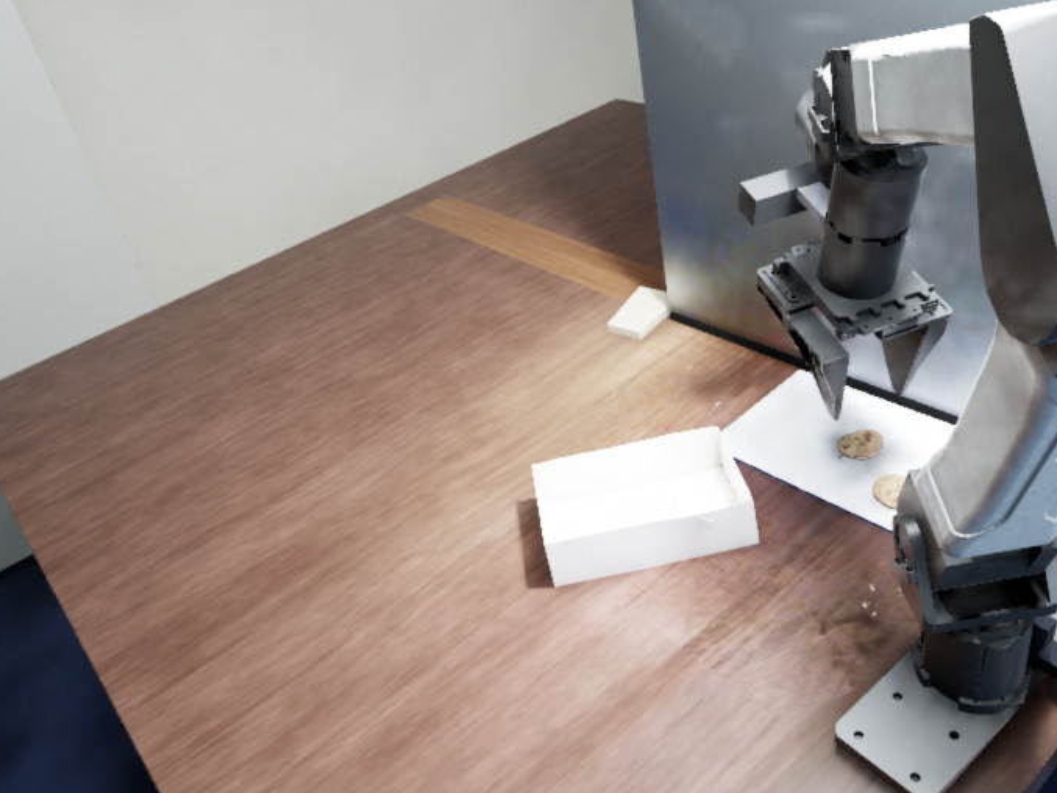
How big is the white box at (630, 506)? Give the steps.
Physical size ≈ 17.9 cm
Edge pixels: (541, 526), (744, 482)
Apparent size = √((744 − 541)² + (526 − 482)²) = 208 px
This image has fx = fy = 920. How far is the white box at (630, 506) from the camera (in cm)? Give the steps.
Distance from the camera = focal length × physical size / apparent size = 920 × 17.9 / 208 = 79.2 cm
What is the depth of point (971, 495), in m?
0.485
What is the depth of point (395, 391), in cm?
103.0
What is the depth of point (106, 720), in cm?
166.6
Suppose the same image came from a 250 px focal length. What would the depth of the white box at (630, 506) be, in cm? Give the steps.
Distance from the camera = focal length × physical size / apparent size = 250 × 17.9 / 208 = 21.5 cm
